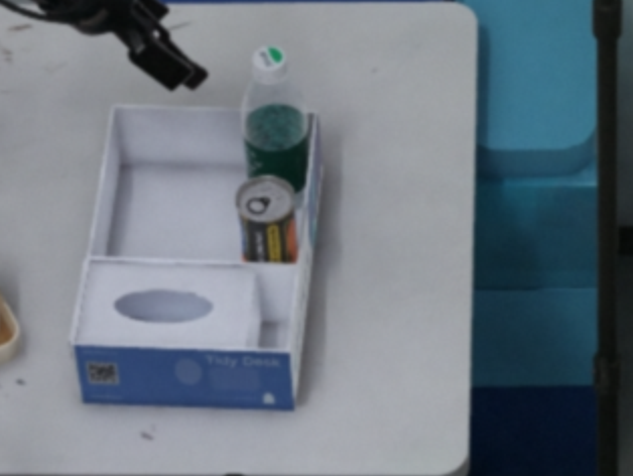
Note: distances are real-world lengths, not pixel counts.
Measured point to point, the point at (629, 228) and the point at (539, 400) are 0.3m apart.
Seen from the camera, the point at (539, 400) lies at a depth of 4.4m.
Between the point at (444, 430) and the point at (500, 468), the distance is 0.6m.
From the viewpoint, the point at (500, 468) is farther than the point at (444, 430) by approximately 0.6m.
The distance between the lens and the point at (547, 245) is 4.2m.
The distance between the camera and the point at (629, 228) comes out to 4.7m.
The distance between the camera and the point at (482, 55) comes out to 4.3m.
